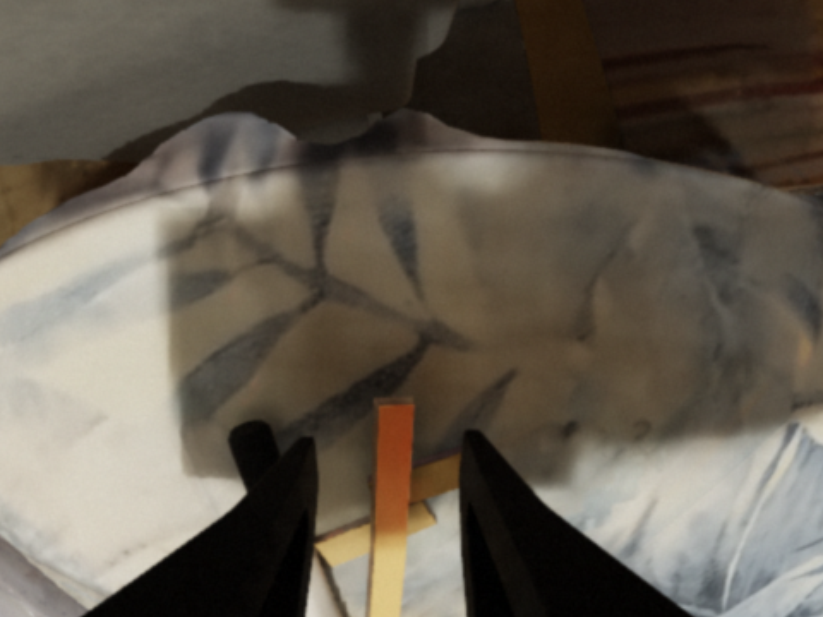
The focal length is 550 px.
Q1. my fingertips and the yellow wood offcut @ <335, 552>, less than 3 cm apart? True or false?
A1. False

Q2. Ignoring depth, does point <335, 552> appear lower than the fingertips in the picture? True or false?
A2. True

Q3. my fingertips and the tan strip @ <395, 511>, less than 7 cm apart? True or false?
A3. True

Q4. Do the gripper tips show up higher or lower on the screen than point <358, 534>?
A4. Higher

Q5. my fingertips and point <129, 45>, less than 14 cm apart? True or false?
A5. True

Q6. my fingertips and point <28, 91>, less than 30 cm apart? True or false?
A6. True

